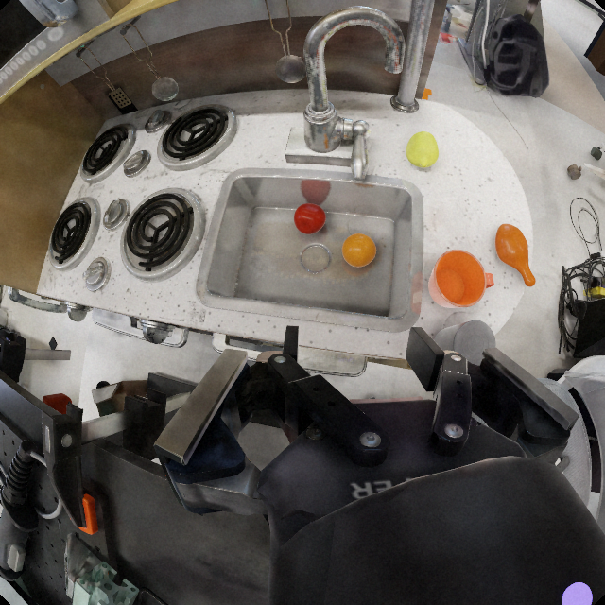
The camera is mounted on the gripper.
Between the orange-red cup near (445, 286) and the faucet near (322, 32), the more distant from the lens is the orange-red cup.
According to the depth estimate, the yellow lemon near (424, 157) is 11 inches from the camera.
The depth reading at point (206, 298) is 13 inches.
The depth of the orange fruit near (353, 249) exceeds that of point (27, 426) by 7 inches.
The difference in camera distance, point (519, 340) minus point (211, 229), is 17 inches.
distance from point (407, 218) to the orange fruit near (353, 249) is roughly 3 inches
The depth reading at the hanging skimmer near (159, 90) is 12 inches.
